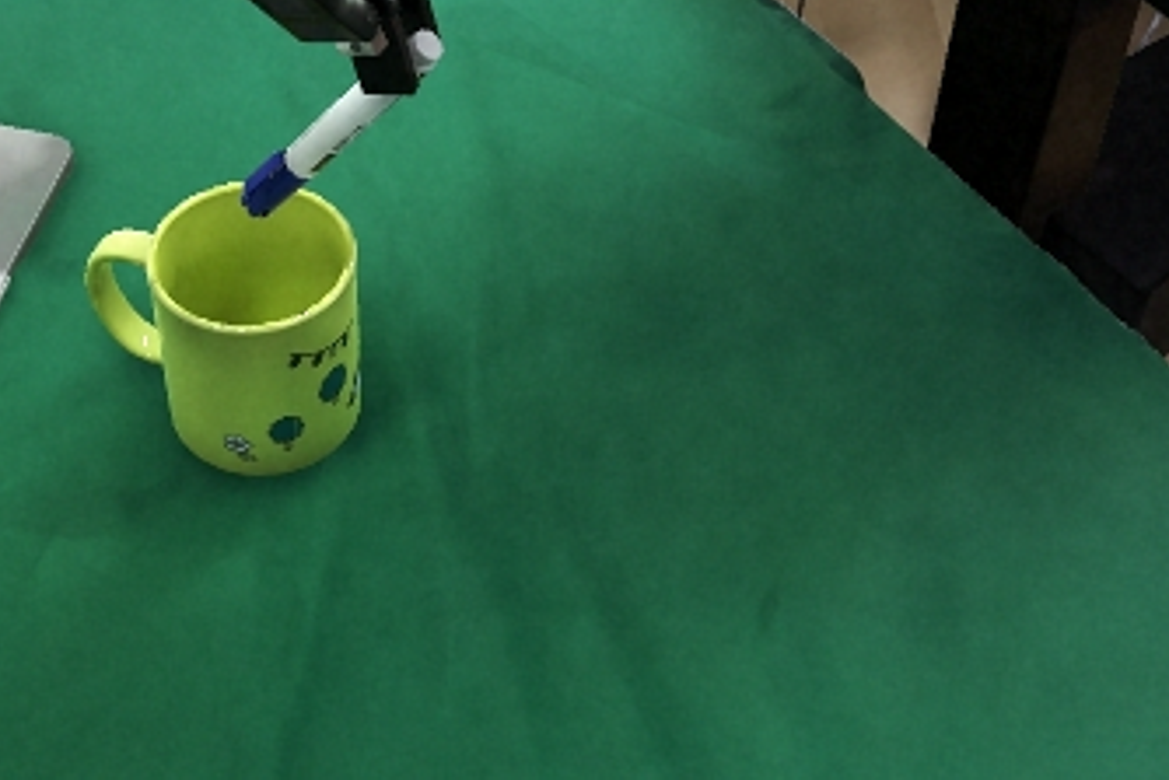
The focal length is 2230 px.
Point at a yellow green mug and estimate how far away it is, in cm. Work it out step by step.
Pixel: (246, 299)
Endpoints: (191, 200), (309, 464)
Apparent size = √((309 − 191)² + (464 − 200)²) = 289 px
Actual size ≈ 12.3 cm
Distance = focal length × actual size / apparent size = 2230 × 12.3 / 289 = 94.9 cm
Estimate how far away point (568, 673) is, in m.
0.89
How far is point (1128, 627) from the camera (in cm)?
90.0
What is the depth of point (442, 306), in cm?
101.4
